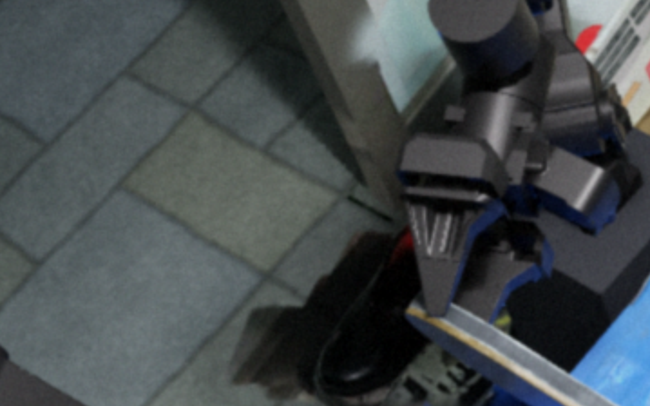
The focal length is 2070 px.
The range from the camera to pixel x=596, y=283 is 1.6 metres.
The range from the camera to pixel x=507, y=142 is 1.3 metres.
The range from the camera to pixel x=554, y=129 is 1.5 metres.
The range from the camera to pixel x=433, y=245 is 1.3 metres.
